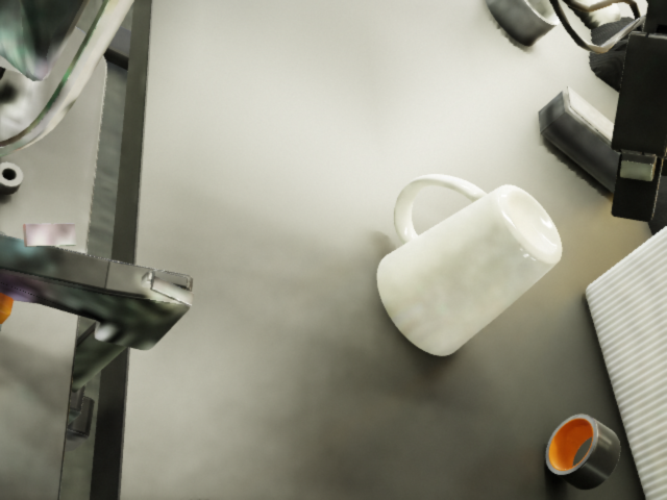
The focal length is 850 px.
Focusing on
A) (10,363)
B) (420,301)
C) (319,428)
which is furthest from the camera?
(420,301)

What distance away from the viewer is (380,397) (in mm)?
522

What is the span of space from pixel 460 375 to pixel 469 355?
2.5 cm

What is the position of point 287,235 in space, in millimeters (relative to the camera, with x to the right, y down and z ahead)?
(-30, -9, 547)

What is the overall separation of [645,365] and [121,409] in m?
0.447

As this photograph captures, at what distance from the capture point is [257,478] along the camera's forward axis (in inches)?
16.93

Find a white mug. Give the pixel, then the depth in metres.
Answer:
[487,246], 0.528 metres

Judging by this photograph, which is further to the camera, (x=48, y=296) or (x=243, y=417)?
(x=243, y=417)

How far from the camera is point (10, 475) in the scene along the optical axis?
1.003 ft

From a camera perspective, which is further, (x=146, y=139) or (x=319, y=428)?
(x=146, y=139)

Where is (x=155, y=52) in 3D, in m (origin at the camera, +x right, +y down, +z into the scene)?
(-0.117, -0.130, 0.563)

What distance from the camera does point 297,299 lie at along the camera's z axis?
0.521m

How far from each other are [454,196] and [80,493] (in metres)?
0.727

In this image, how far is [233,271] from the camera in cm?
49.9

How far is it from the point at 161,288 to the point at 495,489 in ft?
1.021

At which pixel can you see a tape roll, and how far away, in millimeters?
[561, 445], 601 millimeters

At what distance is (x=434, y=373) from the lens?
56.8 centimetres

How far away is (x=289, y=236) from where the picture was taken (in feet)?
1.799

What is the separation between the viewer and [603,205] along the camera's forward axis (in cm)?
91.3
